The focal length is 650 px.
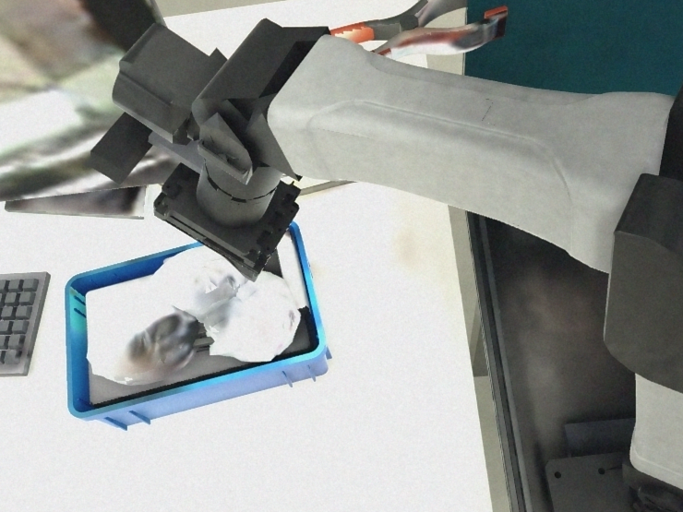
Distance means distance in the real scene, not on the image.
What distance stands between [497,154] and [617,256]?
0.215 feet

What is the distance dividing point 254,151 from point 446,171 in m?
0.122

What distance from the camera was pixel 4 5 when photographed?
1.832 feet

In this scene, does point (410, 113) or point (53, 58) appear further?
point (53, 58)

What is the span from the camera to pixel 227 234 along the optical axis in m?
0.510

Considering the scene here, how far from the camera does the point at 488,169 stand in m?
0.285

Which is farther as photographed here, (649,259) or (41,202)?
(41,202)

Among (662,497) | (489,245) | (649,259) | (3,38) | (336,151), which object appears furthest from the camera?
(489,245)

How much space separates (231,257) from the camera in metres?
0.530

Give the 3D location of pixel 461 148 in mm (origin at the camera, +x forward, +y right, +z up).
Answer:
(288, 53, 47)

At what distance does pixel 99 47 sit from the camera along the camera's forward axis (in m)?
0.605

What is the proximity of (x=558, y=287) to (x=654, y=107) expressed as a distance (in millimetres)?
496

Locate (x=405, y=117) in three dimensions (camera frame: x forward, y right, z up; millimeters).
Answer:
(305, 30, 65)

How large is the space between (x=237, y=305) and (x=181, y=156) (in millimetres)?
222

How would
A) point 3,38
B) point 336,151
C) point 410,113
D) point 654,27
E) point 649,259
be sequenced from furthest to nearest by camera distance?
1. point 654,27
2. point 3,38
3. point 336,151
4. point 410,113
5. point 649,259

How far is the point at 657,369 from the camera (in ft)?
1.017

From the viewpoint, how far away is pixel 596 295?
2.388 ft

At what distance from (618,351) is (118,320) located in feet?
1.643

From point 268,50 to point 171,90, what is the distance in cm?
7.6

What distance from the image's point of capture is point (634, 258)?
24.5 cm

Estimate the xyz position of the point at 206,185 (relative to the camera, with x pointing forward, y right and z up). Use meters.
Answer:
(0.476, -0.099, 0.051)

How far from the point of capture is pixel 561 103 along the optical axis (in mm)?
283

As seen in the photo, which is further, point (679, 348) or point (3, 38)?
point (3, 38)
